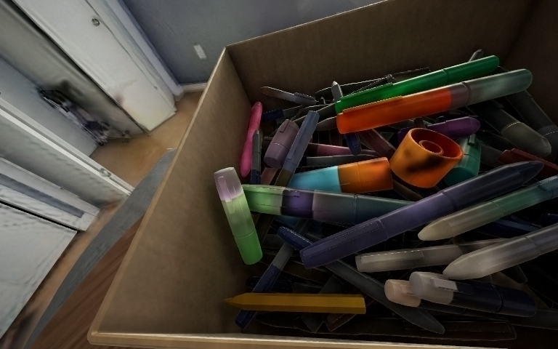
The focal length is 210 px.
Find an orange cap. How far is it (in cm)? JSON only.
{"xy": [429, 159], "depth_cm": 9.7}
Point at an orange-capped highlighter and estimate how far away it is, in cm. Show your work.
Position in the image: (474, 96)
Edges: (336, 124), (532, 77)
Apparent span = sqrt((532 - 336)**2 + (124 - 77)**2) = 202 px
Physical span ~ 11.4 cm
Distance = focal length * physical span / apparent span = 210 * 11.4 / 202 = 11.9 cm
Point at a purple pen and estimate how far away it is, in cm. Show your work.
Position in the image: (487, 183)
Edges: (301, 259), (543, 163)
Apparent span = sqrt((543 - 301)**2 + (259 - 163)**2) = 260 px
Physical span ~ 11.2 cm
Distance = focal length * physical span / apparent span = 210 * 11.2 / 260 = 9.0 cm
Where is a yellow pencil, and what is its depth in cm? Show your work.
Position in the image: (283, 302)
Edges: (223, 299), (365, 304)
Apparent span = sqrt((365 - 223)**2 + (304 - 299)**2) = 142 px
Physical span ~ 6.7 cm
Distance = focal length * physical span / apparent span = 210 * 6.7 / 142 = 9.9 cm
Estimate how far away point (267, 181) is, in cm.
16.6
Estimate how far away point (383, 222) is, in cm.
9.4
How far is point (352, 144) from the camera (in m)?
0.132
